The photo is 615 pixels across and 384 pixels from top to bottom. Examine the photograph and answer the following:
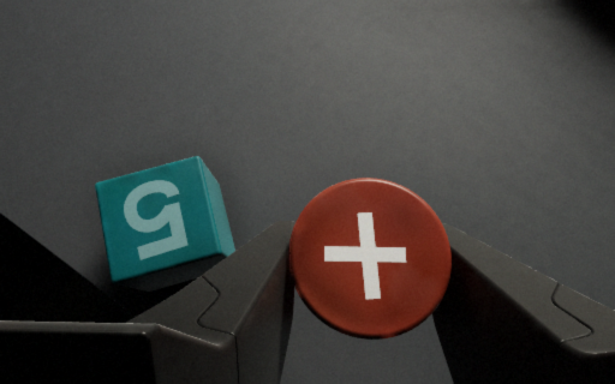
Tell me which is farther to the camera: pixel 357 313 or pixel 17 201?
pixel 17 201

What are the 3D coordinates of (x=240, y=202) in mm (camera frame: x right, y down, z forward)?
(-22, 3, 170)

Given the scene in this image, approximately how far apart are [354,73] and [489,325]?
0.121m

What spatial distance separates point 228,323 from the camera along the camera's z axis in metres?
0.063

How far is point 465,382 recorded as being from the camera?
87mm

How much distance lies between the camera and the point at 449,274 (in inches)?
3.50

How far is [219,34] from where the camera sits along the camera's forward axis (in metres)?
0.185

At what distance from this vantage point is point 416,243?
0.090 meters

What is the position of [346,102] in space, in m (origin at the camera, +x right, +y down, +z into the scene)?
(0.014, -0.031, 0.178)

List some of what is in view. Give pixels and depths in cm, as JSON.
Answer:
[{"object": "teal cube", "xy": [138, 214], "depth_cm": 13.8}, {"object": "red cylinder", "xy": [377, 289], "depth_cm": 8.8}]

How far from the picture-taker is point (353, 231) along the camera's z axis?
0.090m

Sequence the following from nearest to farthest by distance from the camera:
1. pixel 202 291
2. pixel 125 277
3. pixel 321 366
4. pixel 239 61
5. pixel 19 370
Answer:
pixel 19 370
pixel 202 291
pixel 125 277
pixel 321 366
pixel 239 61

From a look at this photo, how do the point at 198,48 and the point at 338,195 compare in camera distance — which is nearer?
the point at 338,195

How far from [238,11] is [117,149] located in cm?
6.7

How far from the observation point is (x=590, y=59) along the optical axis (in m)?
0.180

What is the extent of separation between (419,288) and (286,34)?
125mm

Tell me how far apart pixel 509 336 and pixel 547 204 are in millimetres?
110

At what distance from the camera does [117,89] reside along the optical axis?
181mm
